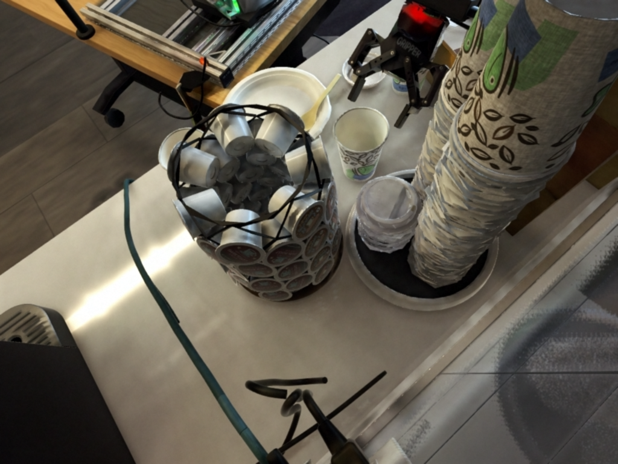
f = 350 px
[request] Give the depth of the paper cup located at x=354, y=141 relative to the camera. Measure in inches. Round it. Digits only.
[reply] 25
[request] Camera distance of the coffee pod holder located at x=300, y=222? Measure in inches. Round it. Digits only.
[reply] 14
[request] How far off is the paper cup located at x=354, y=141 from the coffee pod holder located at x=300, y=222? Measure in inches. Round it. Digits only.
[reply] 13
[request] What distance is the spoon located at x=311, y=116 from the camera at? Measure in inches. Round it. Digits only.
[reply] 28
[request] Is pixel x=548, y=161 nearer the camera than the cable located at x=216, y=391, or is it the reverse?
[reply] pixel x=548, y=161
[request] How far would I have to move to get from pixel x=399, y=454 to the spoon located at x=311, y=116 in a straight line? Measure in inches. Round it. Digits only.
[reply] 24
